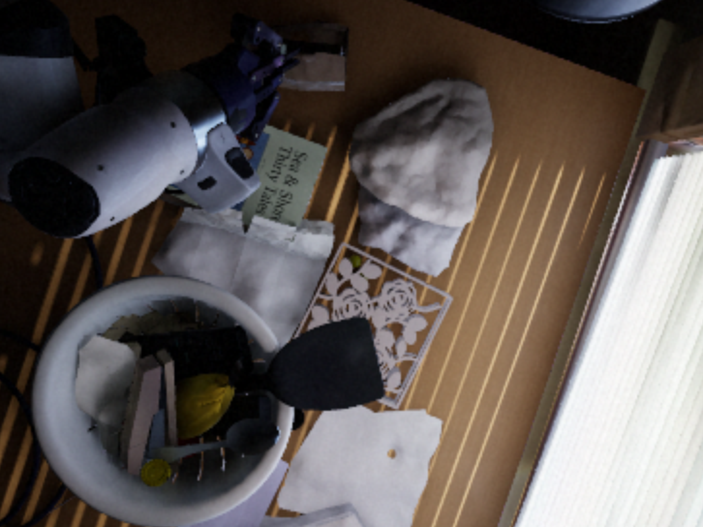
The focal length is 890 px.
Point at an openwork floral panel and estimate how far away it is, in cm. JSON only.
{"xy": [372, 272], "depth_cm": 106.6}
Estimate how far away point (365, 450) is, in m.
1.120
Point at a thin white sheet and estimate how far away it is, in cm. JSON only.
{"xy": [337, 448], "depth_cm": 111.5}
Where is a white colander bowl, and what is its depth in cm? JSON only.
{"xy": [59, 371], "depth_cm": 92.6}
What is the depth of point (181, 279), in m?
0.921
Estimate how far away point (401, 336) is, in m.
1.112
